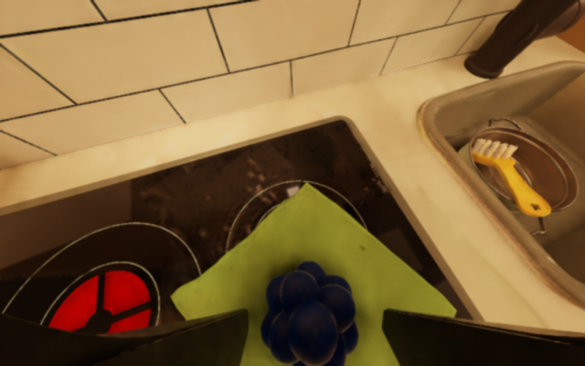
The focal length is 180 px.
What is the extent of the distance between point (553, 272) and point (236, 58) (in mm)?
242

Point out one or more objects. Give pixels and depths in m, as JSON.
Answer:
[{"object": "yellow utensil", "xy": [526, 193], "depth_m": 0.166}, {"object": "blue berry", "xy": [311, 333], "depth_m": 0.059}]

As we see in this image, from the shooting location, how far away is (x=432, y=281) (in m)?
0.103

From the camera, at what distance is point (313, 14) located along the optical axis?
0.117 meters

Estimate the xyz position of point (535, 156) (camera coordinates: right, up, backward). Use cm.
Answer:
(27.5, 2.9, -19.9)

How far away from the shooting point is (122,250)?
107mm

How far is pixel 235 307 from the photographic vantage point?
94 millimetres

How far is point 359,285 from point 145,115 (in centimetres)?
19.1

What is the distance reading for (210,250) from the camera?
0.355 feet

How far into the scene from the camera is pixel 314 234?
110 millimetres

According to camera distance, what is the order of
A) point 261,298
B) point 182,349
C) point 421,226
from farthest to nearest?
1. point 421,226
2. point 261,298
3. point 182,349

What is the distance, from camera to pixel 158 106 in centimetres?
13.3

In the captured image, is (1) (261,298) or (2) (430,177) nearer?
(1) (261,298)

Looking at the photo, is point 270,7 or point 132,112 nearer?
point 270,7

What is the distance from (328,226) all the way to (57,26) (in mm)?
173

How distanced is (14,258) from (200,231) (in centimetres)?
10.8

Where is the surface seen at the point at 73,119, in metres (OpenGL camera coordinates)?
(-0.151, 0.044, -0.121)

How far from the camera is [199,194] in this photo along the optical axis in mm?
123
